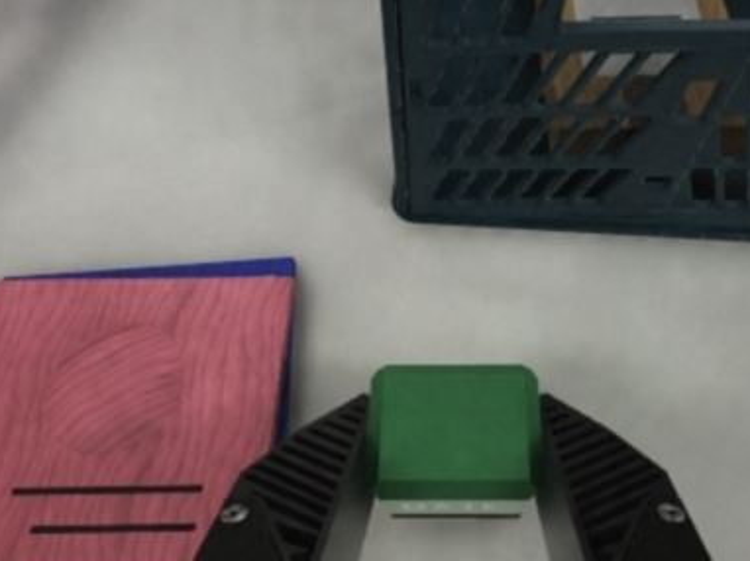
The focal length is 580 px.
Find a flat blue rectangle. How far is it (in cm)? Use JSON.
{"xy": [283, 265], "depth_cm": 24.1}
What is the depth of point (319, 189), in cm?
26.5
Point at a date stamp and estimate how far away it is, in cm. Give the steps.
Location: (487, 422)
Edges: (367, 442), (541, 442)
Span in pixels = 541 - 367 = 174 px
Physical span ≈ 4.3 cm
Distance = focal length × physical span / span in pixels = 580 × 4.3 / 174 = 14.3 cm
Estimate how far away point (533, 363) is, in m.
0.23
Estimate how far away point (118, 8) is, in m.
0.32
